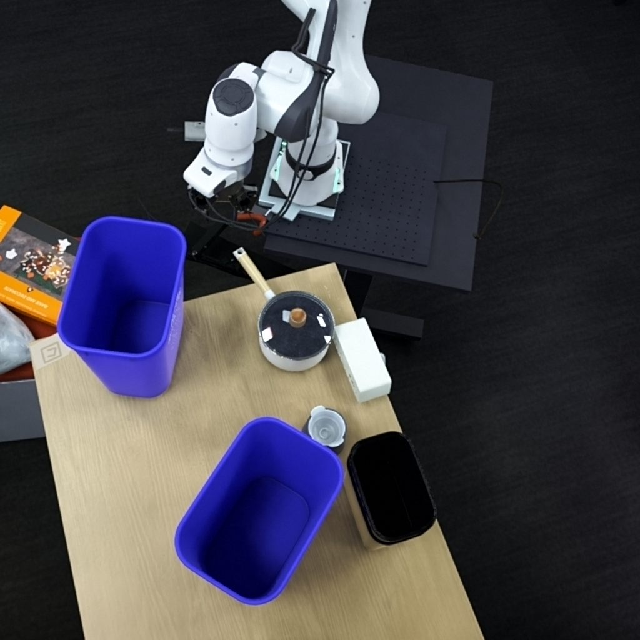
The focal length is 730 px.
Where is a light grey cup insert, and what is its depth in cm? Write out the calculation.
Location: (327, 424)
Opposite edges: (310, 419), (343, 435)
Apparent span = sqrt((343 - 310)**2 + (435 - 419)**2) = 37 px
Real span ~ 7.6 cm
Distance from the camera = focal length * real span / apparent span = 730 * 7.6 / 37 = 149.9 cm
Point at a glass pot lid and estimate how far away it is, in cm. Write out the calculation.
Location: (294, 313)
Opposite edges: (257, 325), (334, 325)
Apparent span = 334 - 257 = 77 px
Real span ~ 17.1 cm
Distance from the camera = focal length * real span / apparent span = 730 * 17.1 / 77 = 162.1 cm
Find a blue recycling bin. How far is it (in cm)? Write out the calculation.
Location: (123, 280)
Opposite edges: (107, 389), (139, 220)
Apparent span = sqrt((139 - 107)**2 + (389 - 220)**2) = 172 px
Real span ~ 35.9 cm
Distance from the camera = focal length * real span / apparent span = 730 * 35.9 / 172 = 152.4 cm
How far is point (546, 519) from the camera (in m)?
2.310
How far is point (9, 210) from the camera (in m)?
1.932
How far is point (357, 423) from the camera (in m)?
1.622
